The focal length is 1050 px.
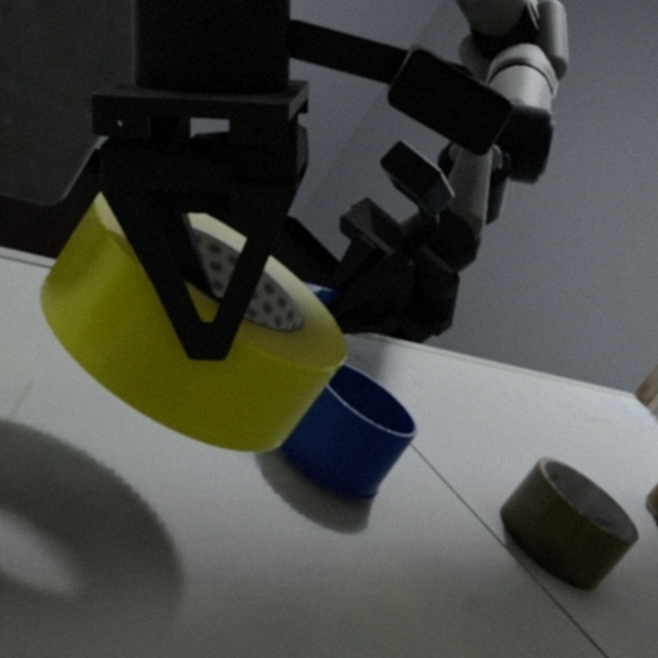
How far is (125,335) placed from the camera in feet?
1.351

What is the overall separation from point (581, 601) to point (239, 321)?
1.314 ft

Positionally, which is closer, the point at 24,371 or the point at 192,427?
the point at 192,427

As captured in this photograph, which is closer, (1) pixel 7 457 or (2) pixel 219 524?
(1) pixel 7 457

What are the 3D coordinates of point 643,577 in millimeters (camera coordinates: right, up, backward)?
(244, -193, -801)

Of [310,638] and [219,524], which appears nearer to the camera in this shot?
[310,638]

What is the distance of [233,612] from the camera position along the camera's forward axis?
1.502 ft

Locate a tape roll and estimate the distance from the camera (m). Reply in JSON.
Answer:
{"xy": [559, 539], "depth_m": 0.693}

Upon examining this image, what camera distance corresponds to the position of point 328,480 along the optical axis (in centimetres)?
60.7

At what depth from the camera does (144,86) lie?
0.375 m

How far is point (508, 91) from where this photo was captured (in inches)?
35.65

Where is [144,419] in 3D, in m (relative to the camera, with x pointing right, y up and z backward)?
(-0.096, -0.047, -0.556)

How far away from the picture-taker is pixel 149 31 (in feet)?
1.202

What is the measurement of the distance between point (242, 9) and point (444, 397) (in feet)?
1.870

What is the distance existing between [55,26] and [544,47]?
0.468 metres

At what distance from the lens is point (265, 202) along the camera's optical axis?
1.204 feet

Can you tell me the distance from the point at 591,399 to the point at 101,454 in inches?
32.42

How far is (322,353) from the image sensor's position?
17.84 inches
